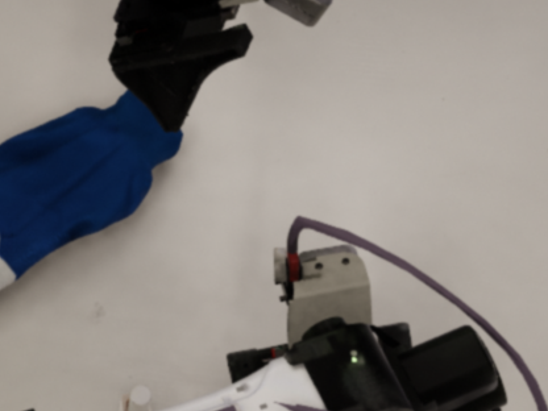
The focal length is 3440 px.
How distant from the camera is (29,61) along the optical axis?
2656 mm

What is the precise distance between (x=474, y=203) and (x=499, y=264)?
5.4 cm

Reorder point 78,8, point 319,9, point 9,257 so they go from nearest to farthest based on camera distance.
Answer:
point 319,9 < point 9,257 < point 78,8

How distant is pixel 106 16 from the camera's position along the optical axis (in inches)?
105.53

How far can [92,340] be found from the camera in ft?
8.37

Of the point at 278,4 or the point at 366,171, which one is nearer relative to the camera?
the point at 278,4

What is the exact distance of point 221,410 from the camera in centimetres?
216.0

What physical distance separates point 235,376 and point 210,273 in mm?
217

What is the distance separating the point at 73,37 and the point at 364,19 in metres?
0.23

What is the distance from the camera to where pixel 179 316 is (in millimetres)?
2567

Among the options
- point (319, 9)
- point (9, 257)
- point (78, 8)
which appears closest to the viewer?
point (319, 9)

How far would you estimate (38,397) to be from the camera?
2527mm

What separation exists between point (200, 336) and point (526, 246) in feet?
0.86

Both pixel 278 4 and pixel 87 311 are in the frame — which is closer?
pixel 278 4

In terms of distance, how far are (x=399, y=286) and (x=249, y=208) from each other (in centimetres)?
12.9

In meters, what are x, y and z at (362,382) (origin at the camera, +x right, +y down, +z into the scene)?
(0.057, 0.113, 2.200)

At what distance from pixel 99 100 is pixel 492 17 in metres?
0.32

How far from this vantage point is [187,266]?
2.59 m

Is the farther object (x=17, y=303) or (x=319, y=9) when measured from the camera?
(x=17, y=303)

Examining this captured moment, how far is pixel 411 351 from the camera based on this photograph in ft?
7.44

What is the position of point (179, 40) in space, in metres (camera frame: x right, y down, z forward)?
(-0.064, -0.112, 2.328)

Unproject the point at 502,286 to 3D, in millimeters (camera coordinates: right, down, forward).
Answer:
(173, 61, 2603)

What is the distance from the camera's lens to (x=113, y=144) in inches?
100.99
